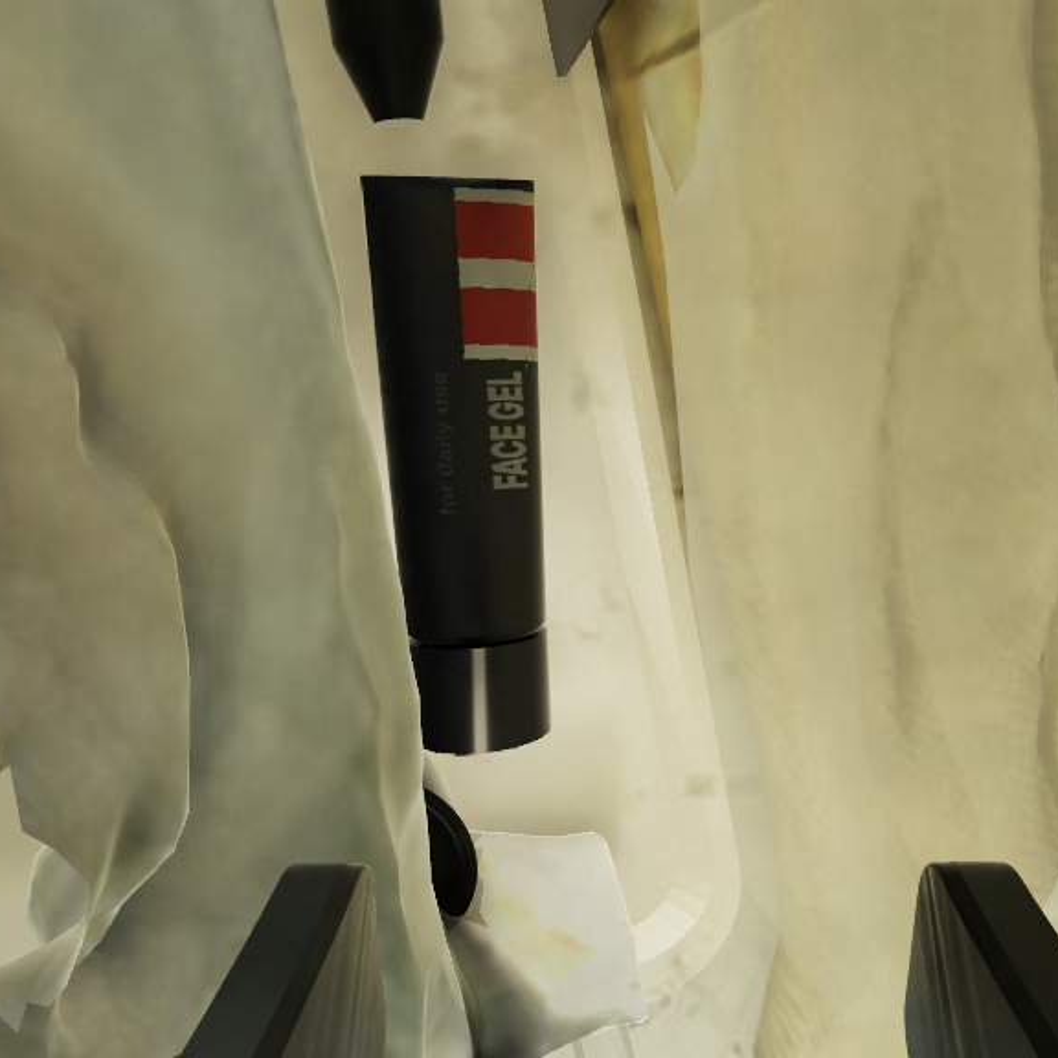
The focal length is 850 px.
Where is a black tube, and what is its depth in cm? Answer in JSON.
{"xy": [469, 316], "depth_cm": 18.0}
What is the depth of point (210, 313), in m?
0.102
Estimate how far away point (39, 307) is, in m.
0.095
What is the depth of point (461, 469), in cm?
18.0
